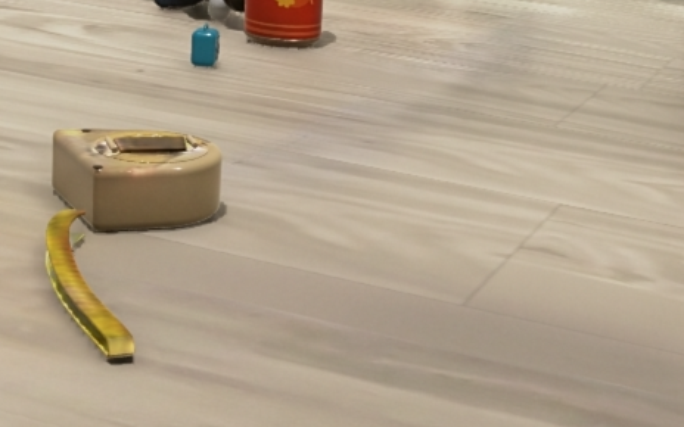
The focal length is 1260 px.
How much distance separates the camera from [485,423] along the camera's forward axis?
40.0 centimetres

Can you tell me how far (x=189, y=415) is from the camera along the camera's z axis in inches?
15.57

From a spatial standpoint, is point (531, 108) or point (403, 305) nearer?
point (403, 305)

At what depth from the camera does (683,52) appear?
3.464 ft

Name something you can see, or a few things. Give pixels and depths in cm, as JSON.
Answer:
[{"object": "beige tape measure", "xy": [121, 183], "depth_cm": 53.6}]

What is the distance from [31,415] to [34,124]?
0.328 m

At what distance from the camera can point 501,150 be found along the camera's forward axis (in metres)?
0.709

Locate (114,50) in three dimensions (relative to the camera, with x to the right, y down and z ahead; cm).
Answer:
(-15.5, -11.2, 88.2)

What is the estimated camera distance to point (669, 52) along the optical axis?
1.051 metres

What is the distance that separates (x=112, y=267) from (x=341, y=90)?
0.342m

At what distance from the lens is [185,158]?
55.1 cm

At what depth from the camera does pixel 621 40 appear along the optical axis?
108.6 cm

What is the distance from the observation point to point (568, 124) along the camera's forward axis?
0.780 m

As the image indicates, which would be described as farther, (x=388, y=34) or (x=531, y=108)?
(x=388, y=34)

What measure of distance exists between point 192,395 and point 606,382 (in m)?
0.140

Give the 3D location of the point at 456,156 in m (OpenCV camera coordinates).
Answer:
(0.063, -0.031, 0.690)

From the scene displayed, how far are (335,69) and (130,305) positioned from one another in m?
0.434

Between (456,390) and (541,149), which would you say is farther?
(541,149)
